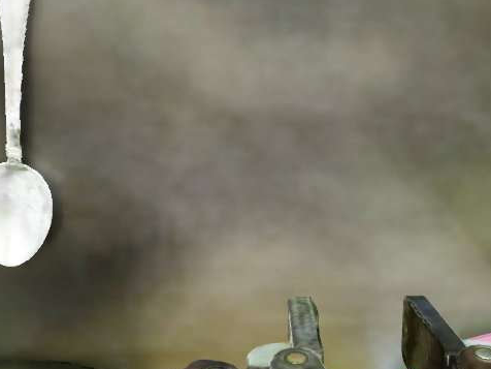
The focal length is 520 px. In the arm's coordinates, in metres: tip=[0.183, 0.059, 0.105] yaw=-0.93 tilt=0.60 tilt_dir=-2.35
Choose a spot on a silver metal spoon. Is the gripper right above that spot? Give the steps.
Silver metal spoon: pixel (27, 213)
Going straight down, the gripper lands at: (301, 117)
Gap right in the picture ≈ -0.135 m
Gap up in the picture ≈ -0.046 m
Picture right, in the arm's axes = (cos(yaw), sin(yaw)) = (cos(-0.93), sin(-0.93)) = (0.598, -0.802)
Picture up, in the arm's axes = (-sin(yaw), cos(yaw)) = (0.802, 0.598)
Move = gap right × picture right + gap up × picture up = -0.135 × (0.598, -0.802) + (-0.046) × (0.802, 0.598) = (-0.118, 0.081) m
Goal = tip + move = (0.183, 0.059) + (-0.118, 0.081) = (0.065, 0.140) m
Distance to move = √((-0.118)² + 0.081²) = 0.143 m
Lined up (within 0.02 m)? 0.143 ≥ 0.02, so no
